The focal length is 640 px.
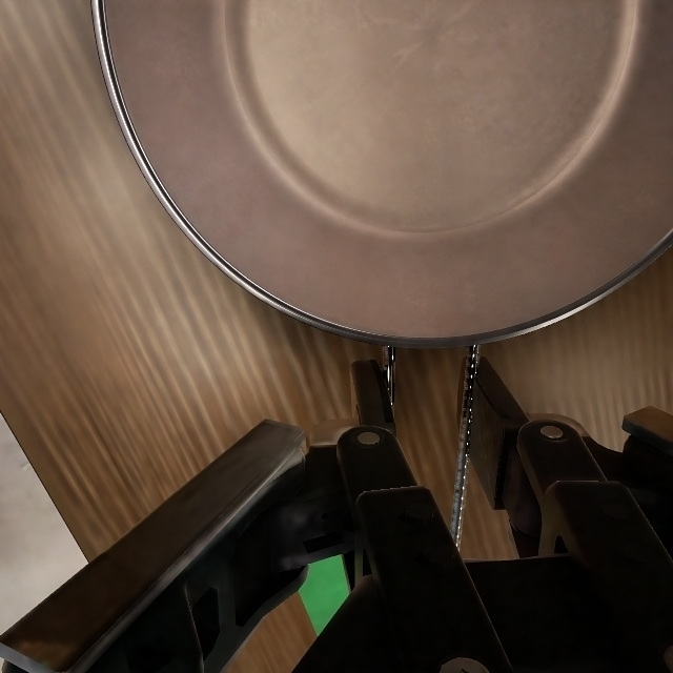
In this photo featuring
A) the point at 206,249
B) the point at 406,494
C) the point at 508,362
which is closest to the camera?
the point at 406,494

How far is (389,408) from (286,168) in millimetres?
62

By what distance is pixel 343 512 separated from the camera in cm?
12.0

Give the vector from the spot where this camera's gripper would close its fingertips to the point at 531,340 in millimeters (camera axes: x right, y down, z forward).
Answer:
(33, -13, 11)

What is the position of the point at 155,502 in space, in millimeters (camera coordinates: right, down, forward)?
(-55, 50, 194)

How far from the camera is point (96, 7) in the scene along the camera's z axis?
0.394 feet

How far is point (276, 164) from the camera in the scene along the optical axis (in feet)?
0.50

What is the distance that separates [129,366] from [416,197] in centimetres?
9.0

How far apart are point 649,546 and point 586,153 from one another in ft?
0.33

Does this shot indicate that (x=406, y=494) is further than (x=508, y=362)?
No

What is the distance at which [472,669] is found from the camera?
70mm

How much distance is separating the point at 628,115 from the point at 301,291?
3.41 inches

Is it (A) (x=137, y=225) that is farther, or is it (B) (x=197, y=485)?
(A) (x=137, y=225)

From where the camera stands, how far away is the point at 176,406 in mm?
182

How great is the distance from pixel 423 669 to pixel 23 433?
0.15 meters

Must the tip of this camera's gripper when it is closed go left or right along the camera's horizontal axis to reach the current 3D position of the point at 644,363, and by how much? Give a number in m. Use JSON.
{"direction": "right", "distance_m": 0.067}

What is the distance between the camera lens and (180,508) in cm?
9.8

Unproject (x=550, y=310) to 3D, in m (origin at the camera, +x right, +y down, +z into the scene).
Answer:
(0.049, -0.006, 0.147)

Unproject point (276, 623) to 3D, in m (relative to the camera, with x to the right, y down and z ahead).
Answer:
(-0.020, 0.095, 0.213)

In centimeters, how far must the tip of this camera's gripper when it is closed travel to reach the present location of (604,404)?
6.1

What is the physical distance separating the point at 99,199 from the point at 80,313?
0.03 meters

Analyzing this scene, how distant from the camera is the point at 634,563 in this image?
8.5cm

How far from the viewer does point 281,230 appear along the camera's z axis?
0.492ft

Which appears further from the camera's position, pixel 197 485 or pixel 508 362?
pixel 508 362

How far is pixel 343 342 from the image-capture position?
17.8 cm

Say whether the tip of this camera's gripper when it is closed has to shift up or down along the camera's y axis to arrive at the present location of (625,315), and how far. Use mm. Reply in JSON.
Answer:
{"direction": "up", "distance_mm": 20}

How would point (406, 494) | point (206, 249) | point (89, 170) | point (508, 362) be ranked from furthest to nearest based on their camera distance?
point (508, 362)
point (89, 170)
point (206, 249)
point (406, 494)
